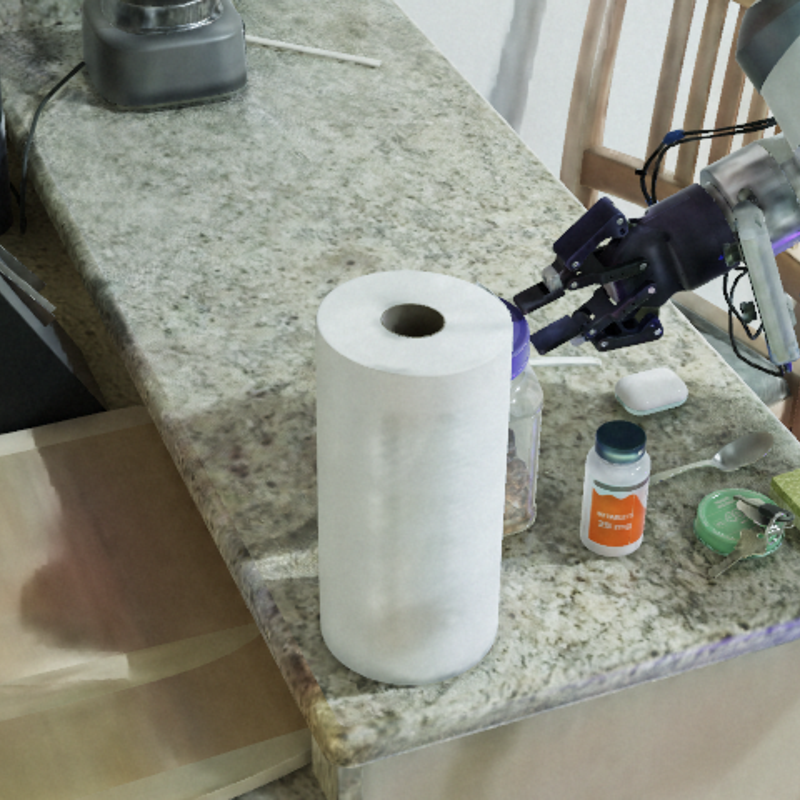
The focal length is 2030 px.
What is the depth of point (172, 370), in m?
1.813
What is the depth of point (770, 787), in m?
1.742
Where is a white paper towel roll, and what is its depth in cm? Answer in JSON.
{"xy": [415, 437], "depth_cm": 136.4}
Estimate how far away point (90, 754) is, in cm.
156.4
